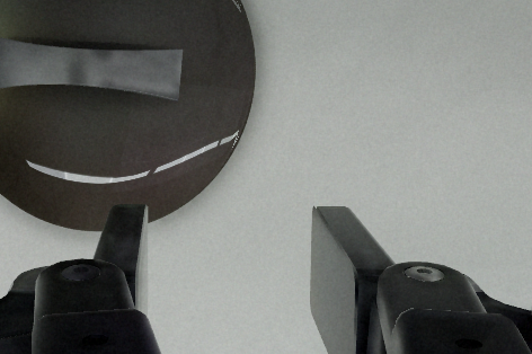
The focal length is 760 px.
Question: Point (122, 50) is the target. How far do I shift sideways and vertically to align?
Answer: left by 0.028 m; up by 0.030 m

Question: How much approach distance remains between the fingertips and point (72, 235)?
Answer: about 0.128 m

Question: Point (72, 235) sits on which side of the fingers, left or right?
Answer: left

Question: depth of point (122, 50)
Answer: about 0.255 m

